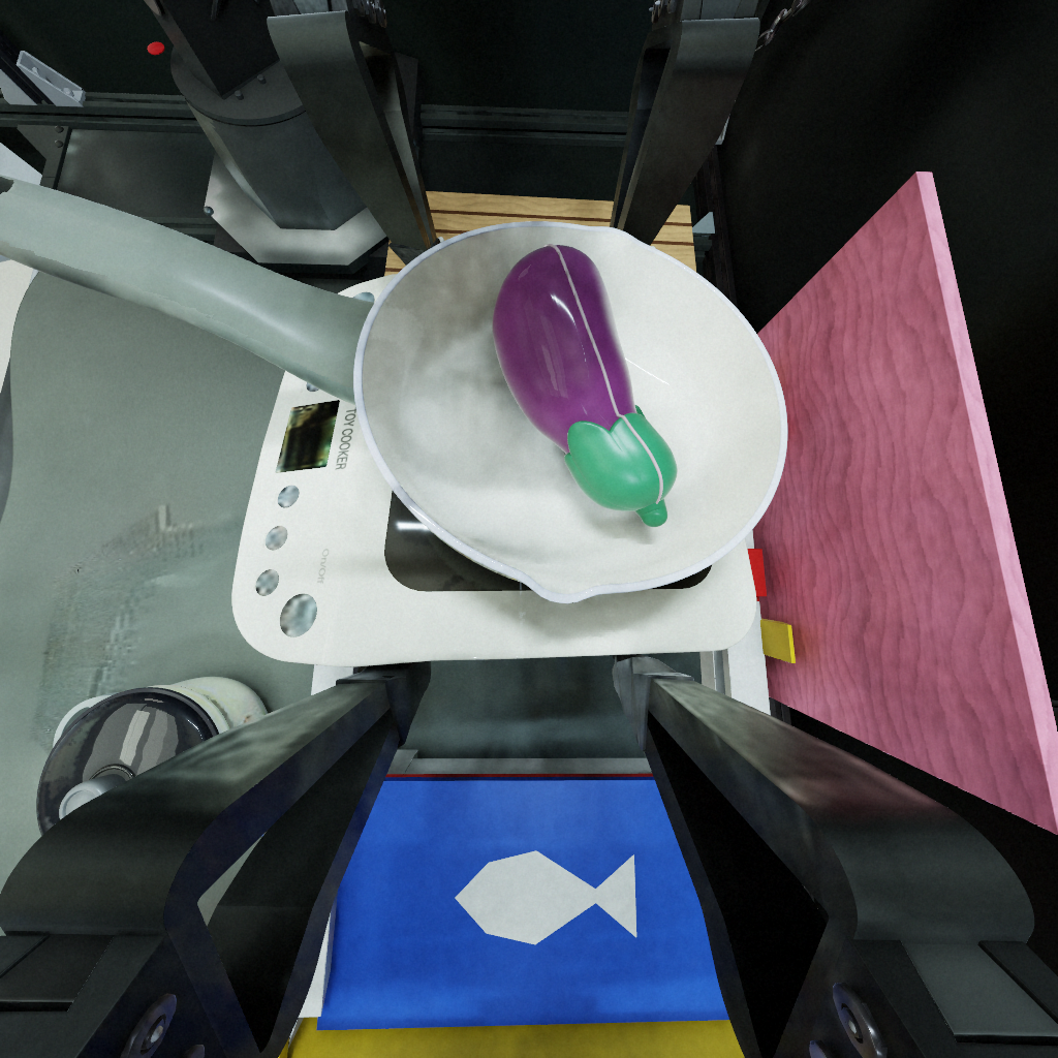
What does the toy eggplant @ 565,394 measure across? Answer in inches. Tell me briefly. Edge to edge, the toy eggplant @ 565,394 spans 1.2 in.
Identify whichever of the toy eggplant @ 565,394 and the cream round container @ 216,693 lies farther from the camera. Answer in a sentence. Checking the toy eggplant @ 565,394 against the cream round container @ 216,693, the farther from the camera turns out to be the cream round container.
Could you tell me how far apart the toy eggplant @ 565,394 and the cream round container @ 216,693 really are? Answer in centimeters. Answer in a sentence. Measured point to point, the toy eggplant @ 565,394 and the cream round container @ 216,693 are 34.1 cm apart.
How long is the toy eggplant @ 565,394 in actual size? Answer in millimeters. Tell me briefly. Lengthwise, the toy eggplant @ 565,394 comes in at around 73 mm.
